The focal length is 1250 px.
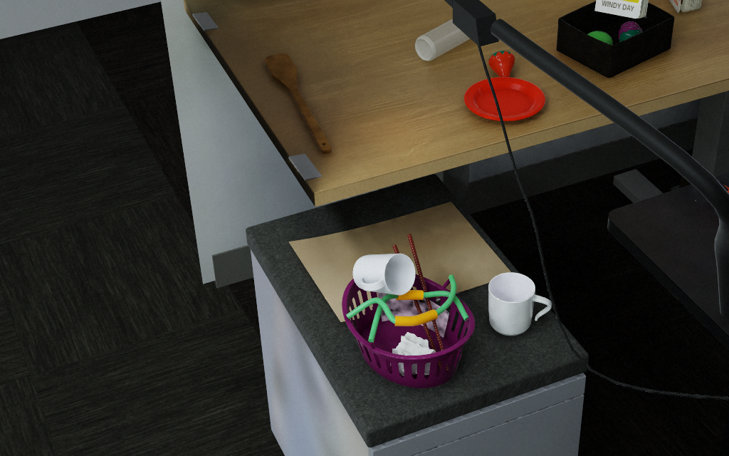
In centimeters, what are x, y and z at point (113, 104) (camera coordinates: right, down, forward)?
(-73.4, -36.1, 366.8)

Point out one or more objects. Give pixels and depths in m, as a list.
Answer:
- white mug (509,312): 1.964 m
- toy strawberry (503,61): 2.208 m
- white cup (390,273): 1.978 m
- wooden spatula (287,75): 2.242 m
- squeeze bottle (438,42): 2.258 m
- purple basket (380,345): 1.993 m

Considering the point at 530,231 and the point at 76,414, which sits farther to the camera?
the point at 530,231

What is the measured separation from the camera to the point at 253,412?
267.1 cm

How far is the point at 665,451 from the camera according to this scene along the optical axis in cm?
254.5

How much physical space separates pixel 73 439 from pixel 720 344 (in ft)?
4.660

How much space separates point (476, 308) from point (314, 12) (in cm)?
73.0

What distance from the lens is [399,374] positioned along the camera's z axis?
6.242 ft

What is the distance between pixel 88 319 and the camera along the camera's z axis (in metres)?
2.924

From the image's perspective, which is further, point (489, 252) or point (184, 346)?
point (184, 346)

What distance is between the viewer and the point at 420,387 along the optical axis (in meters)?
1.916

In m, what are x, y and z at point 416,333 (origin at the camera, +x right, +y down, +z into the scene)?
(0.083, 0.169, 2.012)

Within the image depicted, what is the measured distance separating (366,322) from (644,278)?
115.6cm

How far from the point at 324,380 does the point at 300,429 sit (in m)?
0.315

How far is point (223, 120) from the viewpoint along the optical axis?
9.092 feet

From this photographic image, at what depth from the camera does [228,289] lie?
299.1cm

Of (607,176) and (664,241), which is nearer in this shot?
(664,241)

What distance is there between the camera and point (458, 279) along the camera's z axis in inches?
83.14
